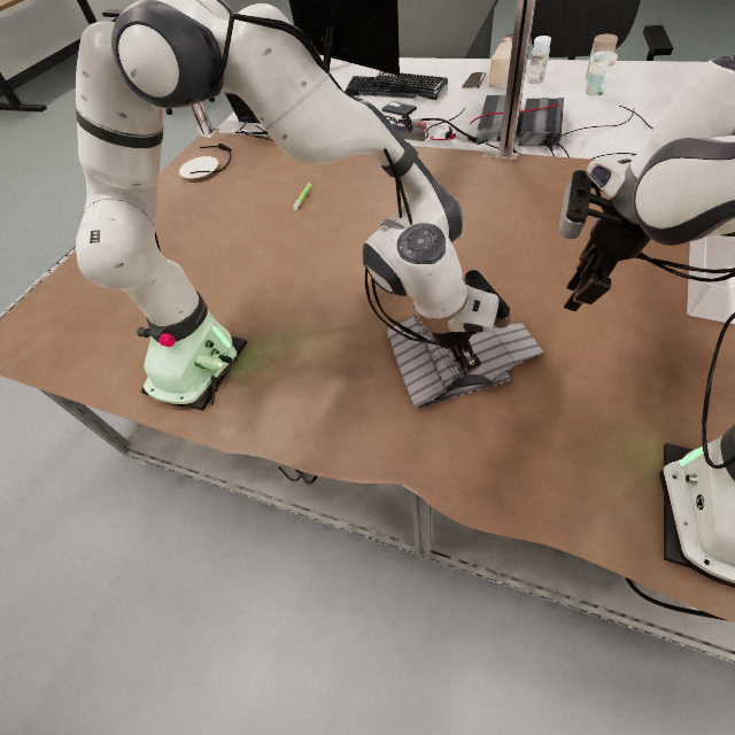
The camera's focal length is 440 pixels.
1. What's the camera's distance to the pale green container at pixel x=600, y=77? (in m)
Approximately 1.52m.
2. From this vantage point, how far off is the point at x=121, y=510? (in m)
It's 1.62m away.
3. distance from the bottle at pixel x=533, y=78 to the pale green container at pixel x=600, y=77? (in m)
Approximately 0.25m.
4. i need the depth for the keyboard at pixel x=357, y=83
(in m)
That's 1.82m.
5. Determine whether the bottle at pixel x=533, y=78 is located at a distance greater than 3m from the camera. True or false?
False
6. Need to know if the white disc at pixel x=188, y=167 is further from the camera than the point at x=380, y=341. True or false?
True
7. How much distance separates the camera from the point at x=672, y=304? (in m)
Looks like 0.98m.
